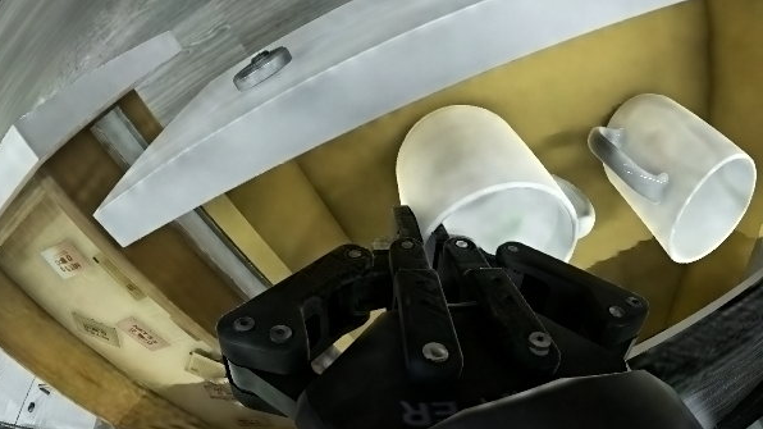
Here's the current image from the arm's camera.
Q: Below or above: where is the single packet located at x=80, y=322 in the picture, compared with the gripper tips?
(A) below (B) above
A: A
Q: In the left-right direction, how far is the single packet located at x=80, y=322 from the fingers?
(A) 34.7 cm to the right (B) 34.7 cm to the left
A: B
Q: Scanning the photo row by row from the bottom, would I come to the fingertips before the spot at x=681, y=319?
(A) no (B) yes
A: A
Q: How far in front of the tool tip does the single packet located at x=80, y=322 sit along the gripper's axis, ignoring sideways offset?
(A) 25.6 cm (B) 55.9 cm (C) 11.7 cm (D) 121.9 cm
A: C
